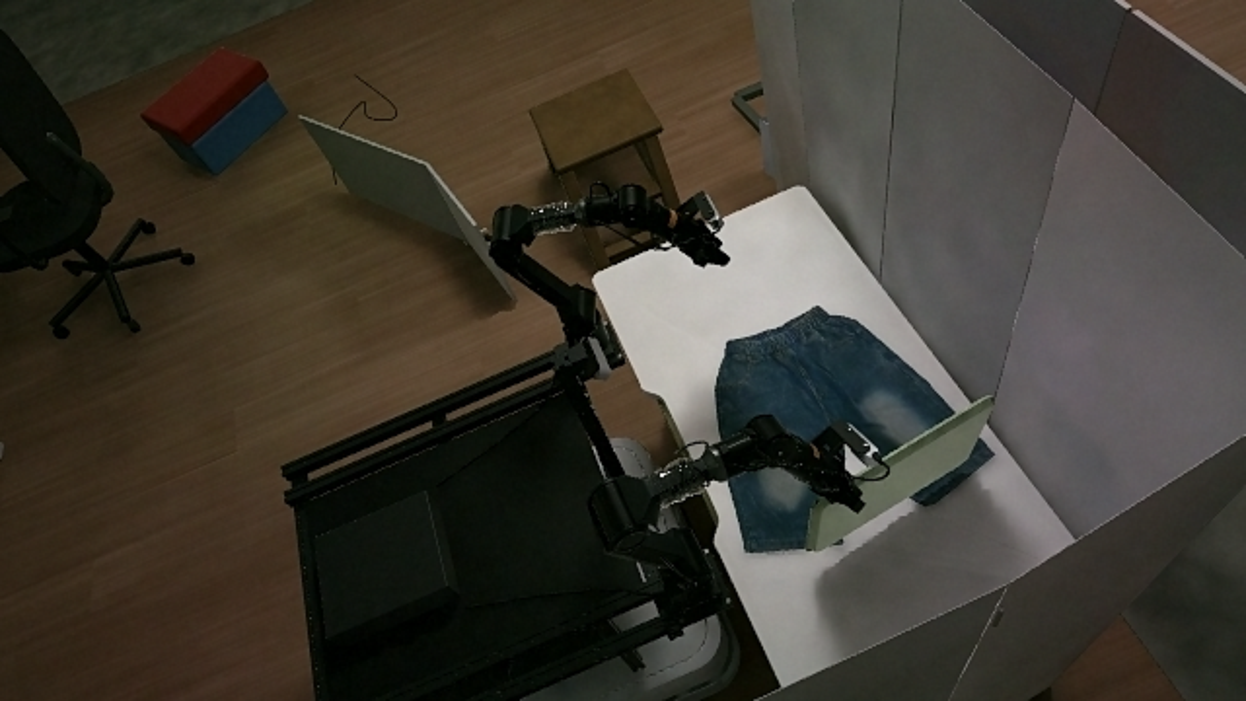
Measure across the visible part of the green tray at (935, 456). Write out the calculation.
Real span ≈ 36.9 cm
Edges: (808, 531), (987, 421)
Span in the image = √((987 − 808)² + (531 − 421)²) = 210 px
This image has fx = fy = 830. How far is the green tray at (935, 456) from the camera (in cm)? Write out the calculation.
Distance = focal length × real span ÷ span in the image = 830 × 36.9 ÷ 210 = 145.8 cm
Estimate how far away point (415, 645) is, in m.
1.658
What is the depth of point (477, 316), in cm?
307.0
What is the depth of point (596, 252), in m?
2.937
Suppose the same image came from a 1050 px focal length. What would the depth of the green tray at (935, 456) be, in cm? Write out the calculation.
Distance = focal length × real span ÷ span in the image = 1050 × 36.9 ÷ 210 = 184.5 cm
